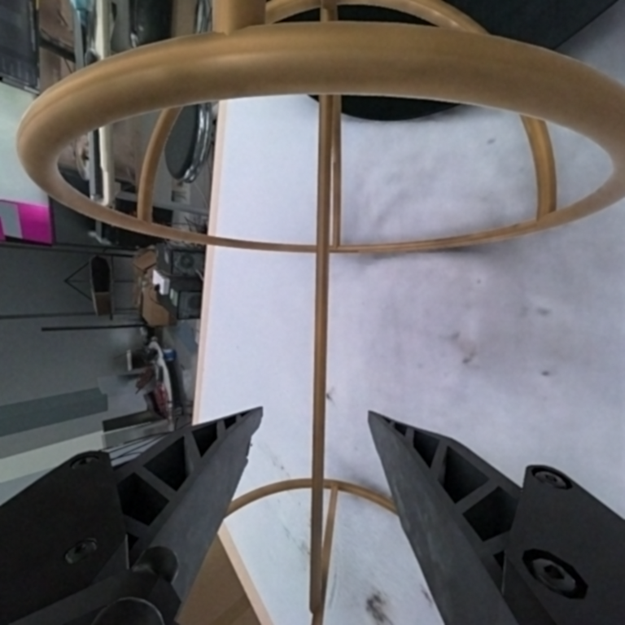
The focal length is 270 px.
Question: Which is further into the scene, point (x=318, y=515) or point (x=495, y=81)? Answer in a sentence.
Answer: It's point (x=318, y=515).

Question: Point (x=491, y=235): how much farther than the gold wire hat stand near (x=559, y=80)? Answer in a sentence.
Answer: Point (x=491, y=235) is 92 mm farther back.

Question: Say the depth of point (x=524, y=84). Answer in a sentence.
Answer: I'd estimate 27 mm.

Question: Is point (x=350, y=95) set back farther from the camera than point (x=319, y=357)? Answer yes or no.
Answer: Yes.

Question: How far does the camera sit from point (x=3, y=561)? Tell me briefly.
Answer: 34 mm.

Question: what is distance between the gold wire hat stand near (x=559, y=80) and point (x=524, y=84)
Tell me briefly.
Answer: Roughly 4 mm.

